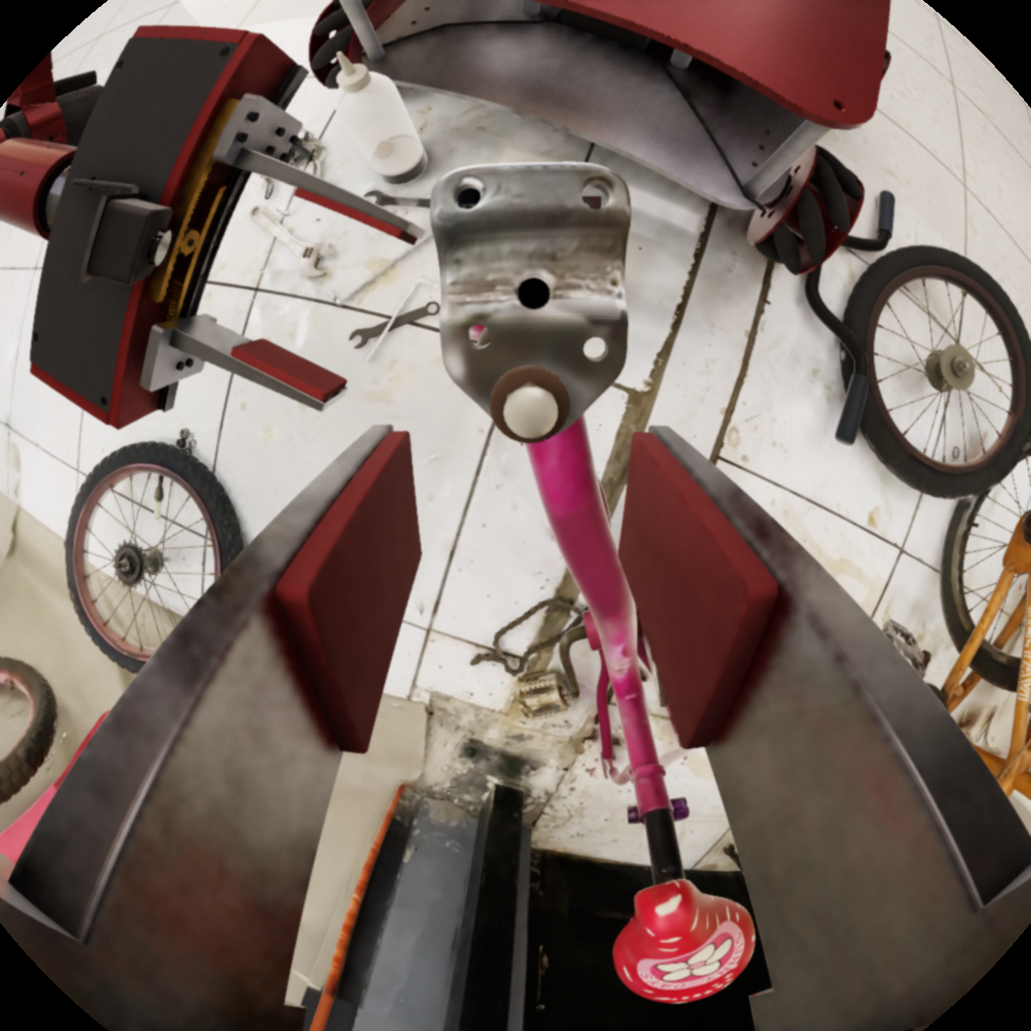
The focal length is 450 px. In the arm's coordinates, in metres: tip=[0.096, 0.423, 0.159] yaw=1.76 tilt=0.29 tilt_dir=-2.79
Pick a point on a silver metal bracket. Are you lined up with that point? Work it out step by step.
Silver metal bracket: pixel (528, 304)
Where the gripper would land: (529, 445)
Gap right in the picture ~ 0.000 m
Gap up in the picture ~ 0.046 m
Picture right, in the arm's axes = (cos(yaw), sin(yaw)) = (cos(1.76), sin(1.76)) = (-0.188, 0.982)
Picture up, in the arm's axes = (-sin(yaw), cos(yaw)) = (-0.982, -0.188)
Move = gap right * picture right + gap up * picture up = 0.000 * (-0.188, 0.982) + 0.046 * (-0.982, -0.188) = (-0.045, -0.009) m
New position = tip + move = (0.096, 0.423) + (-0.045, -0.009) = (0.051, 0.414) m
Distance to move = sqrt((-0.045)**2 + (-0.009)**2) = 0.046 m
Lined up (within 0.02 m)? 0.046 >= 0.02, so no
